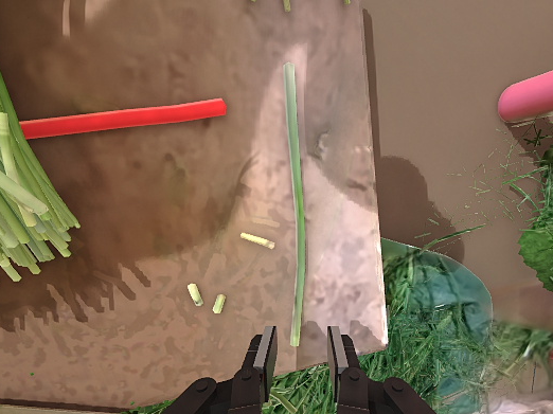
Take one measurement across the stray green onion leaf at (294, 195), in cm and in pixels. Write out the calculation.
True span ≈ 22.4 cm
Opposite edges: (291, 63), (299, 338)
Span in the image = sqrt((299 - 291)^2 + (338 - 63)^2) = 275 px
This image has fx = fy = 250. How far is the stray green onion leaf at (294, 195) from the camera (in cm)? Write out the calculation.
Distance = focal length * true span / span in the image = 250 * 22.4 / 275 = 20.4 cm
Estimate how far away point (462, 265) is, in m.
0.58
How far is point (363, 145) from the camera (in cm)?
20.3
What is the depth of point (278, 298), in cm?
22.6
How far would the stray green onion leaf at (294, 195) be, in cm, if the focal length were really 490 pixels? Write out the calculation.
Distance = focal length * true span / span in the image = 490 * 22.4 / 275 = 39.9 cm
